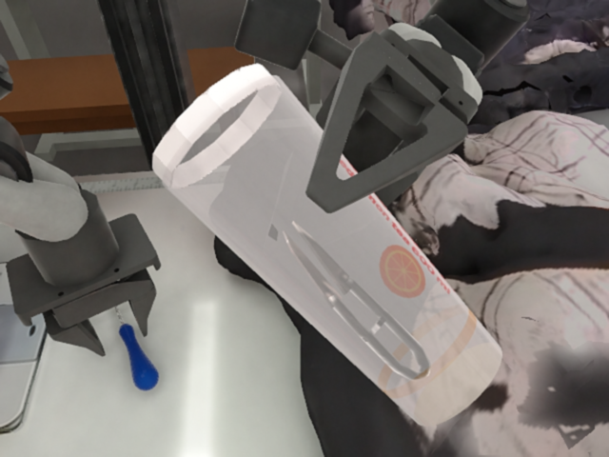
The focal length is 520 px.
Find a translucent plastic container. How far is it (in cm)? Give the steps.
Location: (238, 144)
Endpoints: (192, 102), (482, 392)
Span in pixels = √((482 − 192)² + (392 − 102)²) = 410 px
Physical span ≈ 18.4 cm
Depth = focal length × physical span ÷ span in pixels = 520 × 18.4 ÷ 410 = 23.3 cm
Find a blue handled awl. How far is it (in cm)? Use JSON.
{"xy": [147, 371], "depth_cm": 42.8}
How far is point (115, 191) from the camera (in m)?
0.604
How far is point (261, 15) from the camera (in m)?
0.288
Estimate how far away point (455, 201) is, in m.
0.399
